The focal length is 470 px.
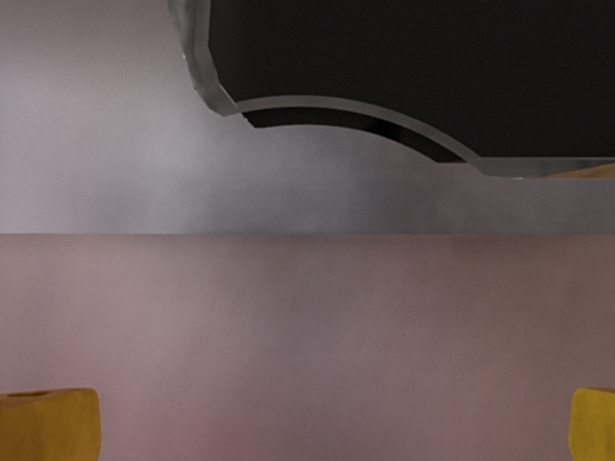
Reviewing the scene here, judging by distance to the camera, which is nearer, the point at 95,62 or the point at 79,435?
the point at 79,435

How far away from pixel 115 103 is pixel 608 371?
19.2cm

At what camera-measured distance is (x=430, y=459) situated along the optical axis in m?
0.182

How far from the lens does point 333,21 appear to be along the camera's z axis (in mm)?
18

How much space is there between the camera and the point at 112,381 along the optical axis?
174mm

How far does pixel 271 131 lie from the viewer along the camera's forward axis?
12.4cm

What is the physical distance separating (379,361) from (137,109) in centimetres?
12.0

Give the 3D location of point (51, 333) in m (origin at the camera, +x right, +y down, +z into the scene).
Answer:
(-0.093, 0.037, 0.170)

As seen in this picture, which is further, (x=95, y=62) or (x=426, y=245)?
(x=426, y=245)

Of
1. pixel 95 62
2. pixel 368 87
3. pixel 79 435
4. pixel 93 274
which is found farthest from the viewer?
pixel 93 274

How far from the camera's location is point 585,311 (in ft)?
0.571

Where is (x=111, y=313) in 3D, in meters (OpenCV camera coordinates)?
(-0.071, 0.030, 0.170)

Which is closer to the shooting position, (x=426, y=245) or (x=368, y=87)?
(x=368, y=87)

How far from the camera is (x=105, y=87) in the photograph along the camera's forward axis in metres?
0.121

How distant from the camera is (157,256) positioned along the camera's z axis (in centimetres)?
16.7

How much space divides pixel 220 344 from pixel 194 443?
4.1cm

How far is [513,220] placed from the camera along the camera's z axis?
13.0 centimetres

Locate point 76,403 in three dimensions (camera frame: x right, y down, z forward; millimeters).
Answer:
(-42, 31, 85)

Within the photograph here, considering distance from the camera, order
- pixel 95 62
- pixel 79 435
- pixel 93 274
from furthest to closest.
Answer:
pixel 93 274, pixel 95 62, pixel 79 435

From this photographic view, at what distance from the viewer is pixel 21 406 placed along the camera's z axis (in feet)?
0.227

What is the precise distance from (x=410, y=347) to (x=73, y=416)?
12.1 cm

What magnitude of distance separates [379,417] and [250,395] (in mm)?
49

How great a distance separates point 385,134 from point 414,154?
0.371 feet
